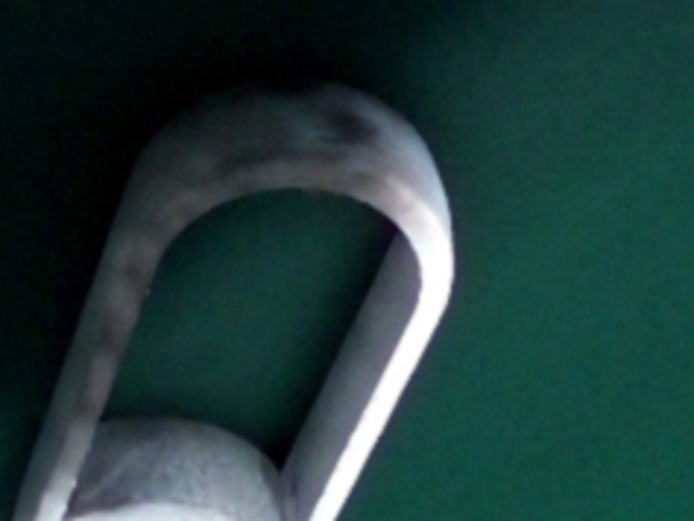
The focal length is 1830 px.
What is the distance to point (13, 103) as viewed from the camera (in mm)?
286

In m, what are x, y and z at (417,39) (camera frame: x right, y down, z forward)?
(0.011, -0.034, 0.284)

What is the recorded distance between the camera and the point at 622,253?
0.319 meters

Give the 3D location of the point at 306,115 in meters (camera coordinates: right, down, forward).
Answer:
(-0.006, -0.022, 0.277)

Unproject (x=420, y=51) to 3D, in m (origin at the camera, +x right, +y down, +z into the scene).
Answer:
(0.011, -0.033, 0.285)

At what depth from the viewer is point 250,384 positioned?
335 mm

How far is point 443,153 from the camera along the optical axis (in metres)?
0.300

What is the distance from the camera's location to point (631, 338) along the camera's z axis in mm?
334

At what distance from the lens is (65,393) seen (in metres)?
0.312

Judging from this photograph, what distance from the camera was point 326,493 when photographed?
324 millimetres

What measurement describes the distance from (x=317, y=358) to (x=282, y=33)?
0.073 metres

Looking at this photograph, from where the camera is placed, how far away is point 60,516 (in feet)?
1.060

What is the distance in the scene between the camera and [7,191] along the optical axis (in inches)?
11.75

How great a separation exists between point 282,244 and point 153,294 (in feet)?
0.082

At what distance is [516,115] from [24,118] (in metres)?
0.079

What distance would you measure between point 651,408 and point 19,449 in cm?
11.8

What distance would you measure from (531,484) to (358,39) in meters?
0.114

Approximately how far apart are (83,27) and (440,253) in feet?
0.214
